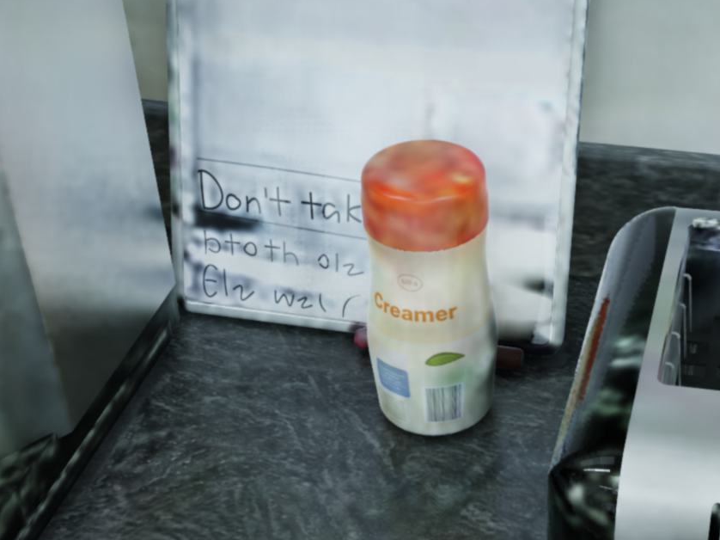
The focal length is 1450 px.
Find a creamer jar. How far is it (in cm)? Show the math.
Position in the image: (450, 346)
Opposite edges: (366, 335), (497, 326)
Span in pixels = √((497 − 366)² + (335 − 326)²) = 131 px
True span ≈ 7.9 cm
Depth = focal length × true span ÷ span in pixels = 1450 × 7.9 ÷ 131 = 87.4 cm
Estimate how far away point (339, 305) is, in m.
0.993
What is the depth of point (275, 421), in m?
0.930
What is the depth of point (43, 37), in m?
0.774
